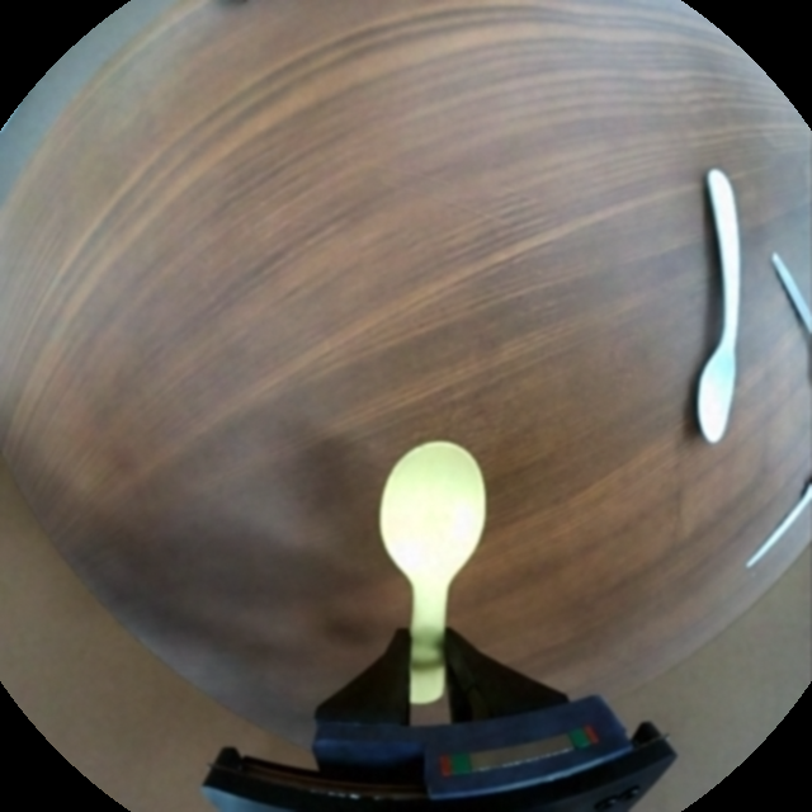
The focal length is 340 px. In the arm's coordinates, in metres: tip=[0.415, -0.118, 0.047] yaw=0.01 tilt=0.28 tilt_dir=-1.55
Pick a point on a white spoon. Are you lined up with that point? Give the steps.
White spoon: pixel (723, 376)
Going straight down, the gripper lands at: (421, 573)
Error right in the image ≈ 0.176 m
Error up in the image ≈ 0.115 m
Image right, in the arm's axes = (cos(yaw), sin(yaw)) = (cos(0.01), sin(0.01)) = (1.000, 0.010)
Image up, in the arm's axes = (-sin(yaw), cos(yaw)) = (-0.010, 1.000)
Move = error right * image right + error up * image up = 0.176 * (1.000, 0.010) + 0.115 * (-0.010, 1.000) = (0.175, 0.117) m
New position = tip + move = (0.415, -0.118) + (0.175, 0.117) = (0.590, -0.001) m
Distance to move = sqrt(0.175^2 + 0.117^2) = 0.211 m
Lined up (within 0.02 m)? 0.211 >= 0.02, so no
